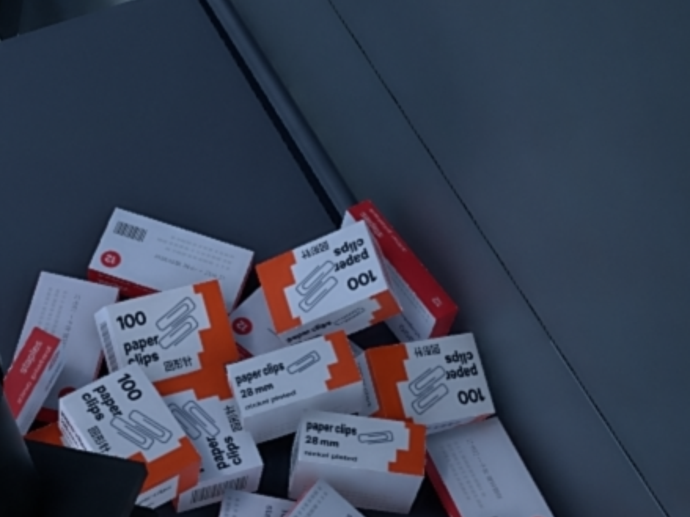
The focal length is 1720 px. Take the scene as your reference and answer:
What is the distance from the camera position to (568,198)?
2.140ft

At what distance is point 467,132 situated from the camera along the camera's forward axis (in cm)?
70.7

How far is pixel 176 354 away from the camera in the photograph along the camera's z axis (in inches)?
28.72

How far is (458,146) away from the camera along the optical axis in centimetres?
71.8

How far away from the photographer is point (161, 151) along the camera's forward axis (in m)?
0.825

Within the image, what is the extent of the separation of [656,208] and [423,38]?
15.3cm

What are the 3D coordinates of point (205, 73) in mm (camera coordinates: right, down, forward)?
(-70, -92, 857)

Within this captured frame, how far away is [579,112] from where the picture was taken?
627mm

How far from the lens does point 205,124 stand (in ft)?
2.751

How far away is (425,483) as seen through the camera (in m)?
0.746

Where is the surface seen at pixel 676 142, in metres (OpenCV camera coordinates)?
(0.108, -0.038, 0.579)

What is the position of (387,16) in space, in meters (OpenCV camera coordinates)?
(0.018, -0.102, 0.738)

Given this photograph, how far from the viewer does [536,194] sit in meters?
0.672

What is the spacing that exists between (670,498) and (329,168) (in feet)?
0.828
